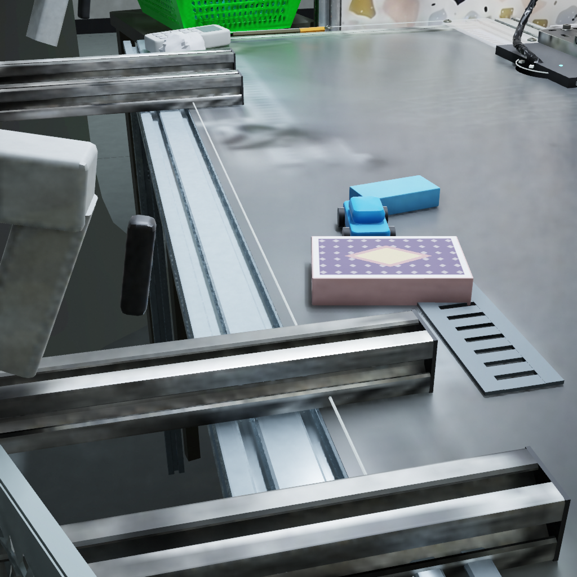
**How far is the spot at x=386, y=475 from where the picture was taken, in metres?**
0.296 meters.

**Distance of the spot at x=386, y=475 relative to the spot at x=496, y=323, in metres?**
0.176 meters.

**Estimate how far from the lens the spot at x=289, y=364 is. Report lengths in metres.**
0.365 meters.

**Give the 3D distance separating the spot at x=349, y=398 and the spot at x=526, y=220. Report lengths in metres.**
0.260 meters.

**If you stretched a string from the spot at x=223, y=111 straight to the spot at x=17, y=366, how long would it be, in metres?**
0.569 meters.

